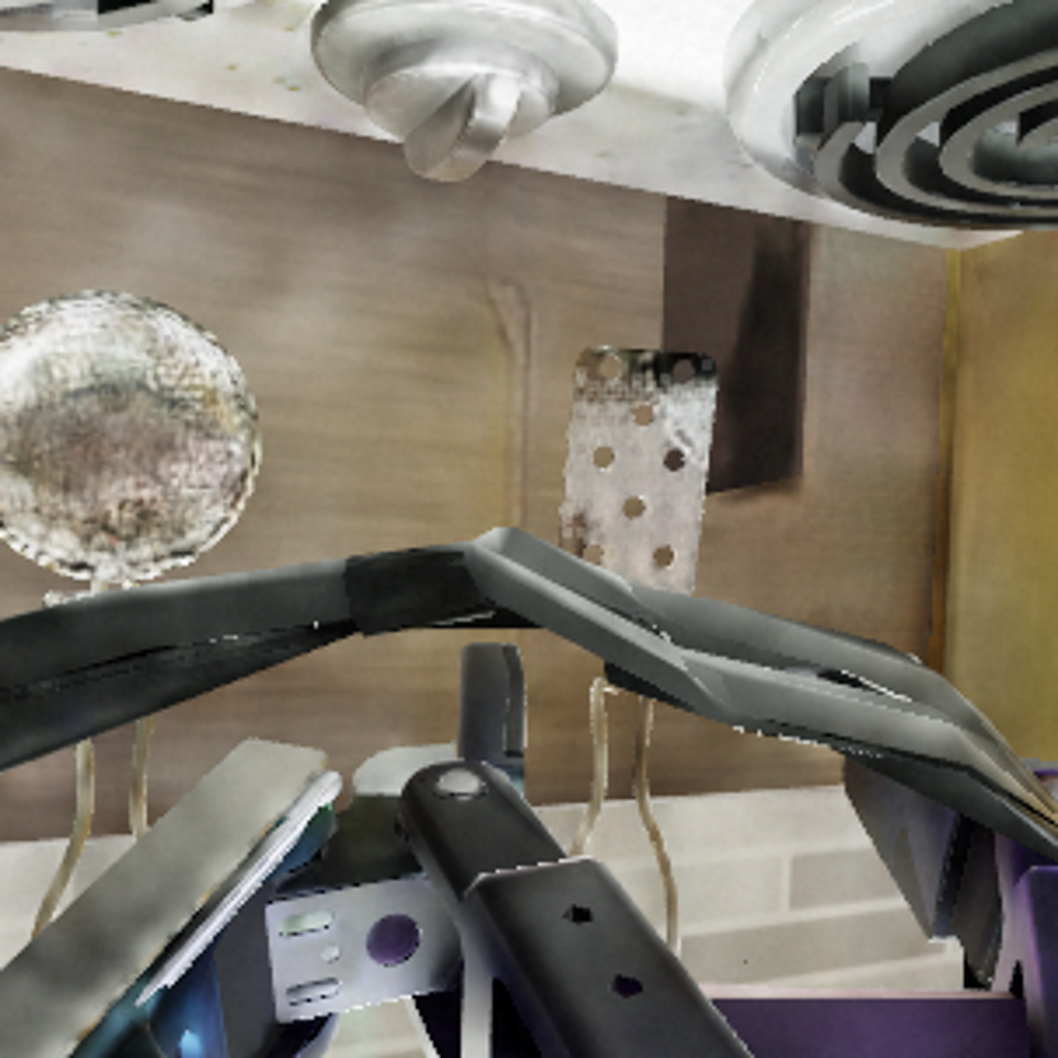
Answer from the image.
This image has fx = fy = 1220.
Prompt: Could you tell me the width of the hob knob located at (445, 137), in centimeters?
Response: ~2.1 centimeters

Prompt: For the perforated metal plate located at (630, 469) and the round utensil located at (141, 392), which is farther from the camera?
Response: The perforated metal plate

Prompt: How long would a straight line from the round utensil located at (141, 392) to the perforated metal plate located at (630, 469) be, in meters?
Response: ~0.089 meters

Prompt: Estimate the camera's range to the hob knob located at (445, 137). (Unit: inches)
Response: ~8.5 inches

